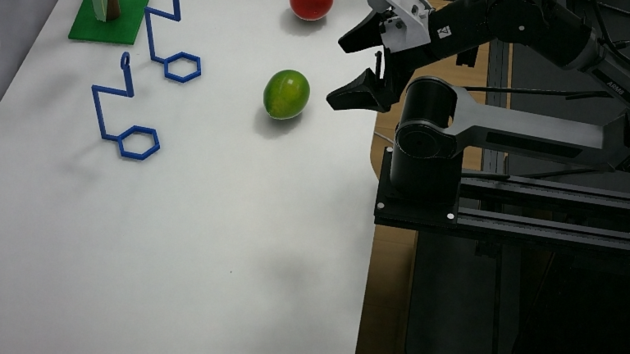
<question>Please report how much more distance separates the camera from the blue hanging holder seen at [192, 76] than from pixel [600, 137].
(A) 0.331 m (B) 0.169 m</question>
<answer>(A) 0.331 m</answer>
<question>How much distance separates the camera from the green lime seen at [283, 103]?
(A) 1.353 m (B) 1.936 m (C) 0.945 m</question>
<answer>(A) 1.353 m</answer>
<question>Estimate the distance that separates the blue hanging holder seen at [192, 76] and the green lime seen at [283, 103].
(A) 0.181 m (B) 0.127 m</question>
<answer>(A) 0.181 m</answer>
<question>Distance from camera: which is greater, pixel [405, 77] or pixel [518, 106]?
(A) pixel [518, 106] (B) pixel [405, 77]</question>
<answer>(A) pixel [518, 106]</answer>
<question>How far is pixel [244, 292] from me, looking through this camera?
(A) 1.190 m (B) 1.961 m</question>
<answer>(A) 1.190 m</answer>
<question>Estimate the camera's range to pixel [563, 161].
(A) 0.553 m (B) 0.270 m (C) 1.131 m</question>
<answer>(C) 1.131 m</answer>
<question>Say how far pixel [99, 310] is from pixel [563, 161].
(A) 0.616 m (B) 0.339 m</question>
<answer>(A) 0.616 m</answer>
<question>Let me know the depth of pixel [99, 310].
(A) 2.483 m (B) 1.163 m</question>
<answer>(B) 1.163 m</answer>
